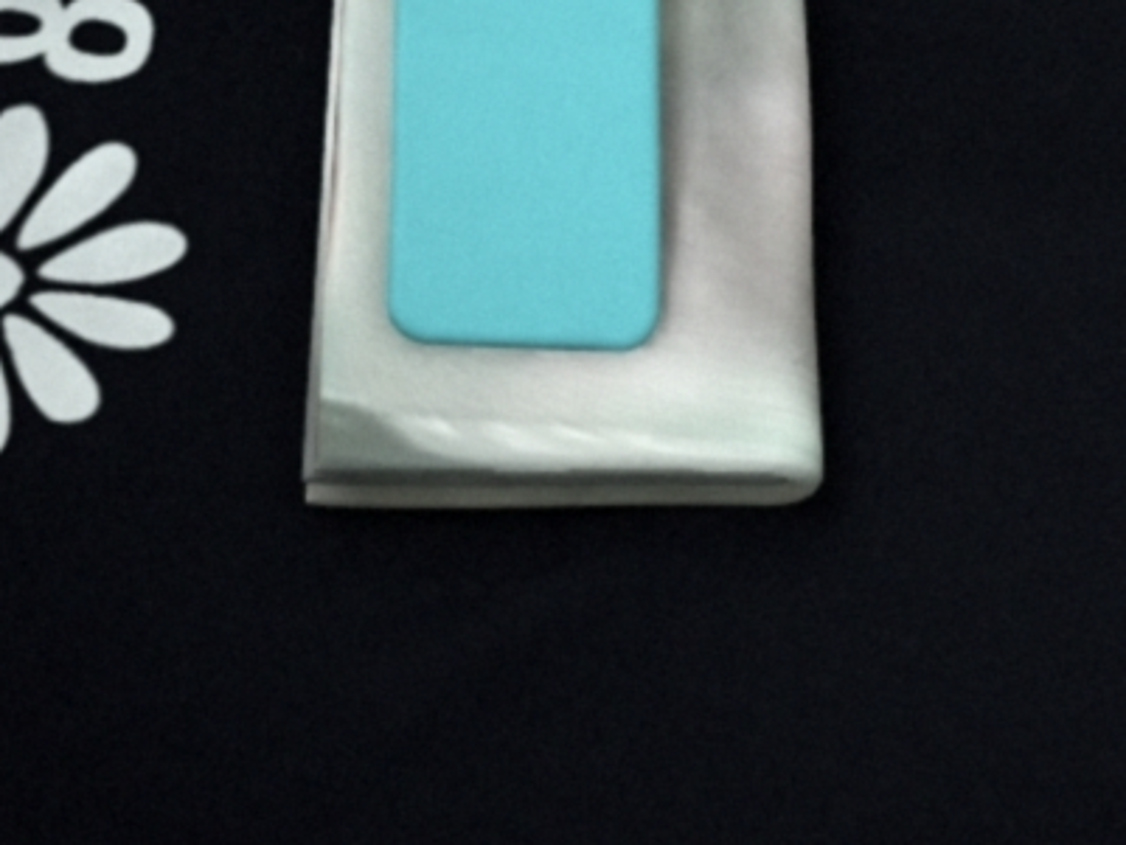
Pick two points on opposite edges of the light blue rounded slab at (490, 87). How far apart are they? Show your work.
True span ≈ 7.0 cm
Endpoints: (393, 87), (659, 87)
Span in the image = 659 - 393 = 266 px
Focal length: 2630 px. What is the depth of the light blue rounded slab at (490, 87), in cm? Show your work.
Distance from the camera = focal length × true span / span in the image = 2630 × 7.0 / 266 = 69.2 cm
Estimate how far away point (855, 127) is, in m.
0.77
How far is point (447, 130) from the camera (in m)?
0.69
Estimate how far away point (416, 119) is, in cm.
69.1
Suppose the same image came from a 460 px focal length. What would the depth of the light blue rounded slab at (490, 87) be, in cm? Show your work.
Distance from the camera = focal length × true span / span in the image = 460 × 7.0 / 266 = 12.1 cm
